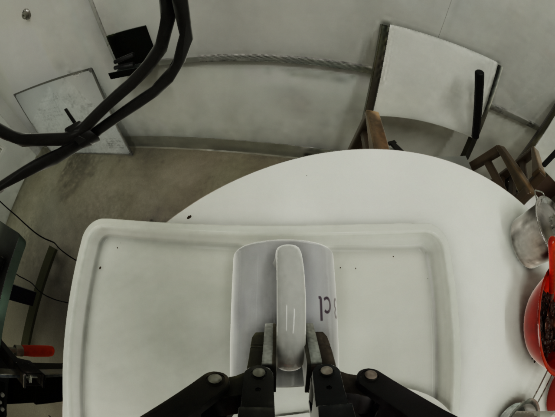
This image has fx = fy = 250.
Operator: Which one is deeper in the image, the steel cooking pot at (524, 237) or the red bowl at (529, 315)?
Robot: steel cooking pot
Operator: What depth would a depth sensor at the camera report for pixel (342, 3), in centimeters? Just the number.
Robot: 54.3
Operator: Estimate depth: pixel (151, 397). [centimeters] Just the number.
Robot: 19.6
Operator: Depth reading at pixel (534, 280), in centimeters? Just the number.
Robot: 23.7
